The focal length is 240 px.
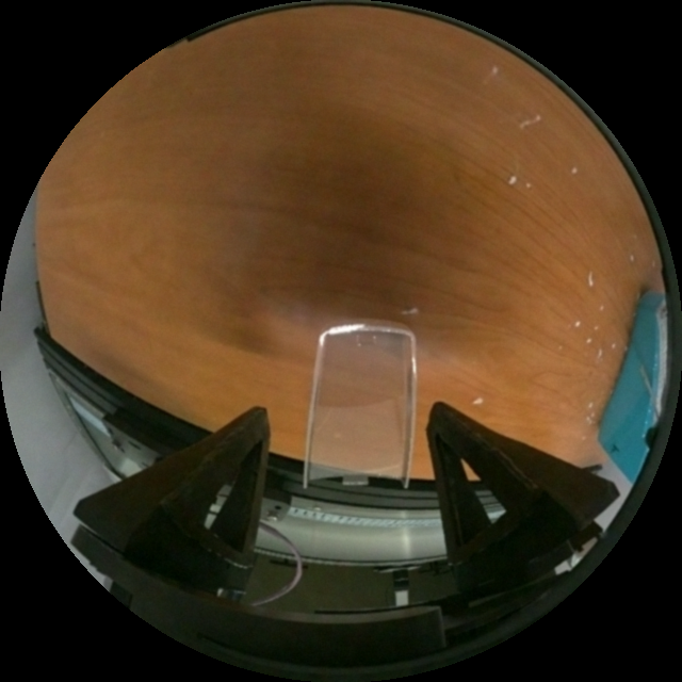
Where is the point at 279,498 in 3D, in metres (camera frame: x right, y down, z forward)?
(-0.050, 0.128, 0.158)

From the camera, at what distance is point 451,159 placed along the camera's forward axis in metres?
0.07

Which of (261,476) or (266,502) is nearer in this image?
(261,476)

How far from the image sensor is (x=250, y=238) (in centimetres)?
8.9

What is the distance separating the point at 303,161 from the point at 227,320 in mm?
82

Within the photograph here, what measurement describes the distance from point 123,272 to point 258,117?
114 millimetres

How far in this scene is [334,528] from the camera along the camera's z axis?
266mm

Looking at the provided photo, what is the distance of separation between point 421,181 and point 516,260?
0.197 feet

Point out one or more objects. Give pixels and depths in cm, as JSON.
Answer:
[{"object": "clear metronome cover", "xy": [380, 407], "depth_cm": 12.9}]

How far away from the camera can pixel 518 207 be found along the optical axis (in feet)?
0.25

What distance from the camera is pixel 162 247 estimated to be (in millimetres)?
89

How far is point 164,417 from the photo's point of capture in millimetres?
161

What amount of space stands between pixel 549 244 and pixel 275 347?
155 millimetres

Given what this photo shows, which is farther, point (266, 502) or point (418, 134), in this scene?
point (266, 502)

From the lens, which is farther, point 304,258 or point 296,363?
point 296,363

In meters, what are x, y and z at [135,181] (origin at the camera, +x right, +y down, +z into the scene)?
(-0.108, -0.084, 0.069)

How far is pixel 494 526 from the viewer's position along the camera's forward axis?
3.9cm

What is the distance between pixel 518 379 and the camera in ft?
0.40
